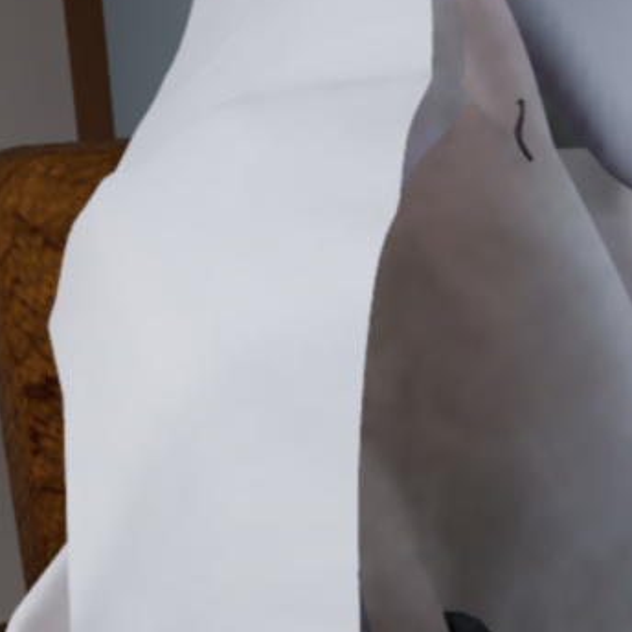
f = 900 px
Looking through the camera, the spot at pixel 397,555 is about 8.2 cm away.
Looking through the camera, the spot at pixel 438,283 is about 11.0 cm away.
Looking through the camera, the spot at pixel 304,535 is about 7.1 cm away.
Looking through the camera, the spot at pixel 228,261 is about 9.7 cm away.
